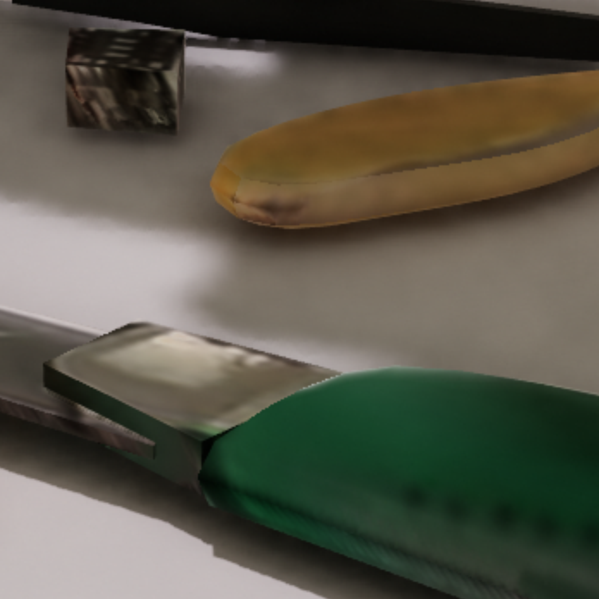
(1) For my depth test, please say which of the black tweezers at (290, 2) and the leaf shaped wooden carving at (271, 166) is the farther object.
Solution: black tweezers
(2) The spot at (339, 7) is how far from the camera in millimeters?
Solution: 381
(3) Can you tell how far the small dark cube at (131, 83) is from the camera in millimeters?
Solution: 349
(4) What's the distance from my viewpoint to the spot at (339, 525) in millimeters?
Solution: 251
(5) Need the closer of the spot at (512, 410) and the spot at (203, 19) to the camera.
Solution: spot at (512, 410)
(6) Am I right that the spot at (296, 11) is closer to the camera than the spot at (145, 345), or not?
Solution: No.
